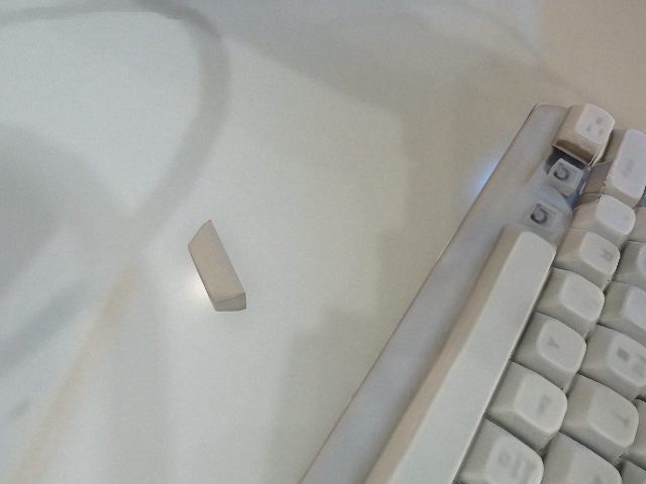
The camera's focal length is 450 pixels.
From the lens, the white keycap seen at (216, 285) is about 118 mm away.
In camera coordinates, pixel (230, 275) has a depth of 118 mm.
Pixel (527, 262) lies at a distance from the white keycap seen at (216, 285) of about 94 mm.
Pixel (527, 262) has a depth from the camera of 139 mm.
